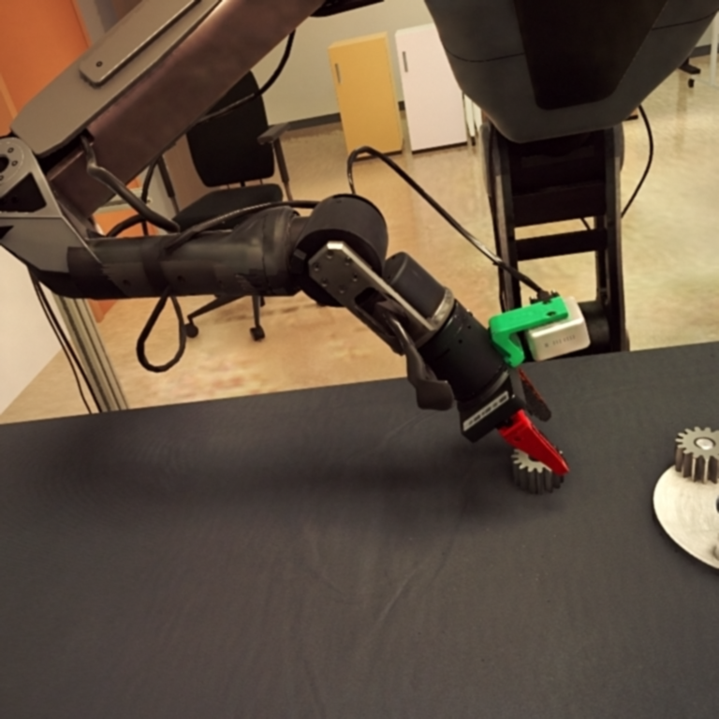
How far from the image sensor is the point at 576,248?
0.96m

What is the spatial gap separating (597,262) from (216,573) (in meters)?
0.75

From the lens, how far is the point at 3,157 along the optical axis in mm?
527

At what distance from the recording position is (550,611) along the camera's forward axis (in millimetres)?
464

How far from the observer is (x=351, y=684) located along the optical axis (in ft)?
1.46

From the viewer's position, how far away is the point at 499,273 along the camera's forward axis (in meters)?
1.02

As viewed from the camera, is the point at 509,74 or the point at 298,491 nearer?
the point at 298,491

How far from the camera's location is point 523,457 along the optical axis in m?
0.57

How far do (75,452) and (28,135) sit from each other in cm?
36.6

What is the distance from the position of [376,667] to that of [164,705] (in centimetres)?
14.8

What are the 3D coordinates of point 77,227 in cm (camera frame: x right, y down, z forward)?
(-21.1, -9.9, 50.0)

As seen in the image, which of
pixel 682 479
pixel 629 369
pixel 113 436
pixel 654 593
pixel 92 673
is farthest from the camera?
pixel 113 436

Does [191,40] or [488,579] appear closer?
[488,579]

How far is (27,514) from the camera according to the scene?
2.205ft

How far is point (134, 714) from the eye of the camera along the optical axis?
0.46 m

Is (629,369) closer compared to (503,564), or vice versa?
(503,564)

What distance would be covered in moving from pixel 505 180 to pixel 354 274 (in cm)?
55.5

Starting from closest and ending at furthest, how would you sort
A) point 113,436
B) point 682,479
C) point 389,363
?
point 682,479, point 113,436, point 389,363

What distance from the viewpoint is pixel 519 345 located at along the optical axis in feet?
1.66

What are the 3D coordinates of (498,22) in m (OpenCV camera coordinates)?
(0.136, -0.329, 0.653)

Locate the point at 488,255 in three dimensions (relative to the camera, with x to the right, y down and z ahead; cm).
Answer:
(11.1, -9.0, 57.8)

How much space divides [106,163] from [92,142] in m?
0.02

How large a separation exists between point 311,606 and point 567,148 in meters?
0.69
